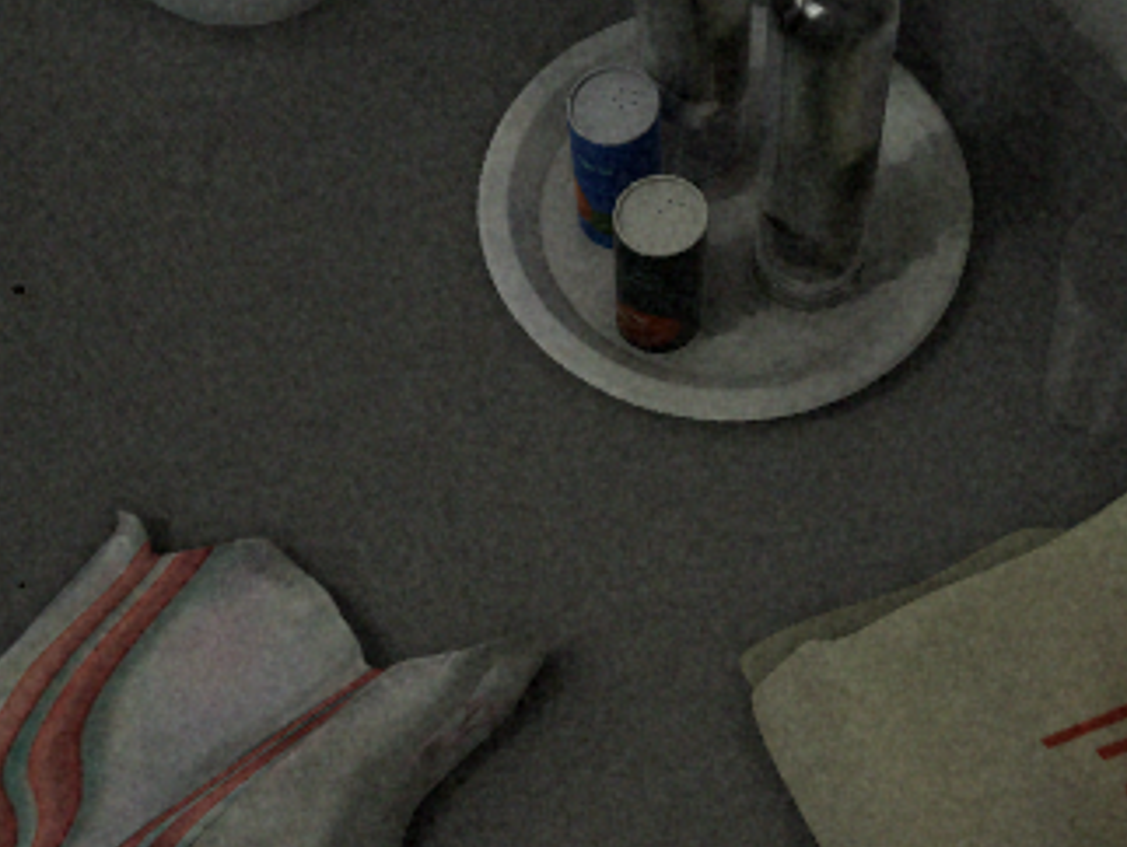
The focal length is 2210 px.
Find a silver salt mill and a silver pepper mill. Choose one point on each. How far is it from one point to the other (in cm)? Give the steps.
Silver salt mill: at (691, 71), depth ≈ 96.1 cm
Silver pepper mill: at (796, 250), depth ≈ 97.7 cm
Offset in the image plane ≈ 9.0 cm
Depth offset = 97.7 - 96.1 = 1.6 cm
Distance = √(offset in the image plane² + depth offset²) = √(9.0² + 1.6²) = 9.1 cm
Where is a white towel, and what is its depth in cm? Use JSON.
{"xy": [85, 792], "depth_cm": 89.8}
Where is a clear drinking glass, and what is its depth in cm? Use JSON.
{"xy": [1114, 337], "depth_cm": 89.1}
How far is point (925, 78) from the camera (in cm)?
109.1
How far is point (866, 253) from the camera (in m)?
1.04
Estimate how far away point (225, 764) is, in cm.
88.8
